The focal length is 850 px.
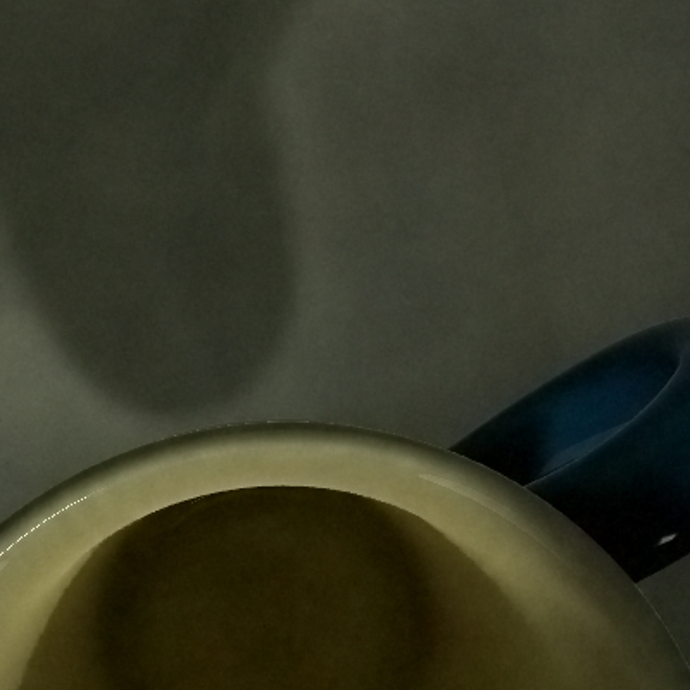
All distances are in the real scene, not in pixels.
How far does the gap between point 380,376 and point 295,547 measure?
60mm

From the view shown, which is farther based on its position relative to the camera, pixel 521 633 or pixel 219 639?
pixel 219 639

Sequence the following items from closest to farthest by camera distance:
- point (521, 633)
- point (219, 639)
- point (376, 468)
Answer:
point (376, 468) < point (521, 633) < point (219, 639)

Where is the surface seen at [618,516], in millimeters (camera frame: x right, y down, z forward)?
(20, 13, 67)

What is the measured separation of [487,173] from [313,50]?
41 mm

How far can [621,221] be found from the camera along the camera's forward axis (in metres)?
0.176

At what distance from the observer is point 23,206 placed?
16.1 centimetres

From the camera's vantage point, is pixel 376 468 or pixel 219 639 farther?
pixel 219 639

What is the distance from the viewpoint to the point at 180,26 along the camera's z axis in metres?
0.167

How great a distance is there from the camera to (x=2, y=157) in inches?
6.36

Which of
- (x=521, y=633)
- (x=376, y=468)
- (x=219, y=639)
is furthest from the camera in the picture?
(x=219, y=639)

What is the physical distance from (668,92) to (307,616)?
12.6cm

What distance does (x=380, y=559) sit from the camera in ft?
0.378

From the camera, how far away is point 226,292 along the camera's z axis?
166 mm

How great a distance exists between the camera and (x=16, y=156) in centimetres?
16.2

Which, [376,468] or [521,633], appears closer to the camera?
[376,468]

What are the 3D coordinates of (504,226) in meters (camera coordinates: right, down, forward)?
(0.030, -0.022, 0.173)

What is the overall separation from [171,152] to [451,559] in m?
0.104

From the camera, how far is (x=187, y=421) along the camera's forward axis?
16.3 centimetres

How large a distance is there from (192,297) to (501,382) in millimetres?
63

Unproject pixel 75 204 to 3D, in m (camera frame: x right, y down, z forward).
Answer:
(-0.053, -0.027, 0.163)

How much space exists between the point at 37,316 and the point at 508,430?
0.333ft

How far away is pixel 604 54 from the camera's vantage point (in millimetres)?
178
